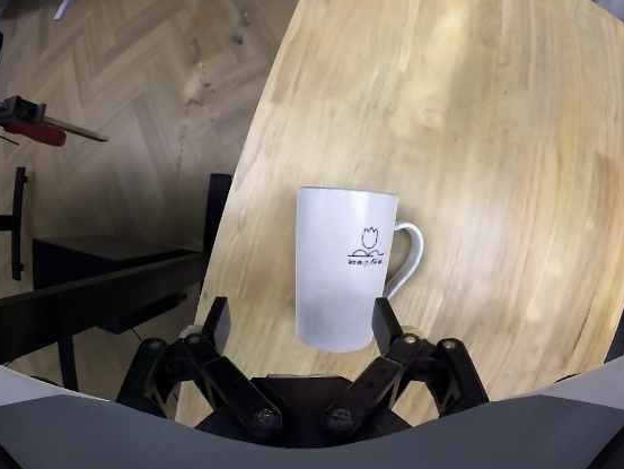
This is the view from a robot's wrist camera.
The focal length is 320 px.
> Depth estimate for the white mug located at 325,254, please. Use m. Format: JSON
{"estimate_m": 0.229}
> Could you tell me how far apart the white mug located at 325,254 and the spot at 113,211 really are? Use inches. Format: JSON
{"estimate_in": 46.1}
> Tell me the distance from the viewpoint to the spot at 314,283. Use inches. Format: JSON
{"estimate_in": 9.3}
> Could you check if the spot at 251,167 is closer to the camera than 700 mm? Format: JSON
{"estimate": true}
